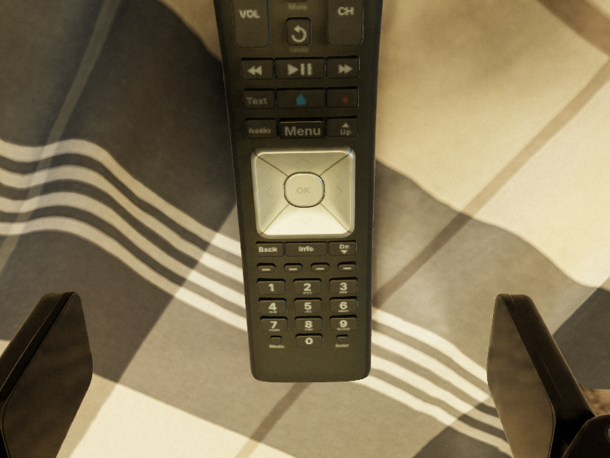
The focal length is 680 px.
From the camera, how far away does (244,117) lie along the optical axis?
0.697 ft

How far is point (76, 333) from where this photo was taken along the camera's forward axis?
0.437ft

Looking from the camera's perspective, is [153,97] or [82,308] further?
[153,97]

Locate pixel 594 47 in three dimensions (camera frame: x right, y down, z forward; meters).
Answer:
(0.091, -0.057, 0.213)

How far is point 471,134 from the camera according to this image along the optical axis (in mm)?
235

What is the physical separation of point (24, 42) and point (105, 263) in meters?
0.105

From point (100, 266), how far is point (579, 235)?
0.194 metres

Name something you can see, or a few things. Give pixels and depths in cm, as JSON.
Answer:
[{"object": "remote control", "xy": [323, 98], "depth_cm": 20.6}]

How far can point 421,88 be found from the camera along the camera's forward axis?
22.8 centimetres

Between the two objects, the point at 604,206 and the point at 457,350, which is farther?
the point at 457,350

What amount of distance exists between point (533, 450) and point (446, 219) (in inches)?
5.99

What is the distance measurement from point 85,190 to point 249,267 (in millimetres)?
75

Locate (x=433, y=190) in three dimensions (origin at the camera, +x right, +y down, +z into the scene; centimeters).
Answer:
(4.7, -1.4, 25.0)

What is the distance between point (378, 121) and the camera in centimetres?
23.7

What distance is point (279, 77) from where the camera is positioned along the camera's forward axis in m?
0.203

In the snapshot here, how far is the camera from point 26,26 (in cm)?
20.6

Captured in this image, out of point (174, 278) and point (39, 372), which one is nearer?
point (39, 372)

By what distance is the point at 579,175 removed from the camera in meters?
0.252
